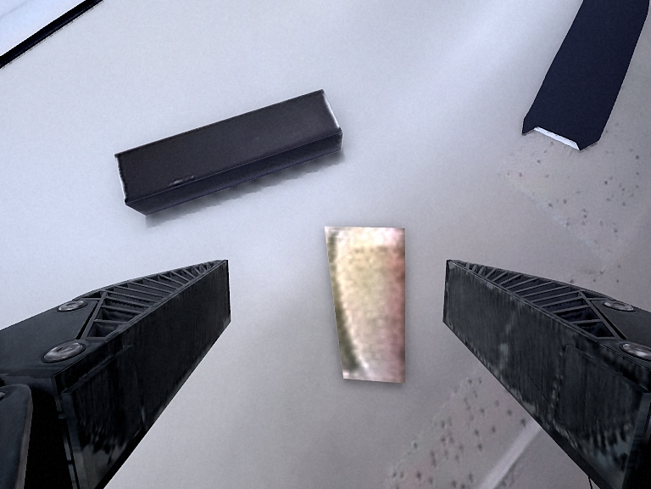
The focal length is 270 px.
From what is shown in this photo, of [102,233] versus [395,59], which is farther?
[395,59]

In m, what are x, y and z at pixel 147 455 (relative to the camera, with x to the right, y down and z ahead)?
(-0.109, 0.129, 0.168)

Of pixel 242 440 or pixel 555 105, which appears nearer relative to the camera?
pixel 242 440

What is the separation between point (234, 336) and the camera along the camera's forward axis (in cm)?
18.5

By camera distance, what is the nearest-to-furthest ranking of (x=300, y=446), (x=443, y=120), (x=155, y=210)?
(x=300, y=446) → (x=155, y=210) → (x=443, y=120)

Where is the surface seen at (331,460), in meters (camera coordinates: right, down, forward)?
(0.003, 0.132, 0.168)

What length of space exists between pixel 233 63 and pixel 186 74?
1.62 inches

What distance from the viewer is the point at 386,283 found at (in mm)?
189

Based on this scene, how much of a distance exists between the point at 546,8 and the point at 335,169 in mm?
258

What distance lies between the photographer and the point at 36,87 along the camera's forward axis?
230mm

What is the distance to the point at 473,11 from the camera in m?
0.25

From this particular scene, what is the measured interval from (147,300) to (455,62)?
0.29 meters

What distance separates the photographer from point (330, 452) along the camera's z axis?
0.17 metres

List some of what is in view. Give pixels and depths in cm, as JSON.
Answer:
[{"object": "dark navy strip", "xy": [599, 57], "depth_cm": 23.9}, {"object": "long thin black strip", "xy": [21, 49], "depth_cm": 23.7}, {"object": "mottled gold-pink card", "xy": [381, 334], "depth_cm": 18.2}, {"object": "black rectangular bar", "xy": [279, 143], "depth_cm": 19.4}]

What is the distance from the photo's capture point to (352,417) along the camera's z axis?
0.571ft

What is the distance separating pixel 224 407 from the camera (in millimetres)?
175

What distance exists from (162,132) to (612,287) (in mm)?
357

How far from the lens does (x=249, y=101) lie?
0.750ft
